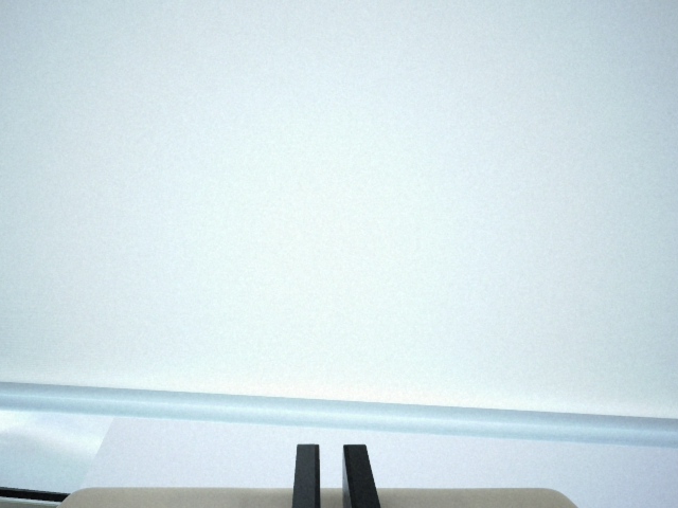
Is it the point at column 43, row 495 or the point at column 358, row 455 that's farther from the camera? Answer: the point at column 43, row 495
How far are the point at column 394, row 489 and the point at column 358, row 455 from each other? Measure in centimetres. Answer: 4.7 cm
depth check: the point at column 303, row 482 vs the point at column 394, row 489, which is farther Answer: the point at column 394, row 489
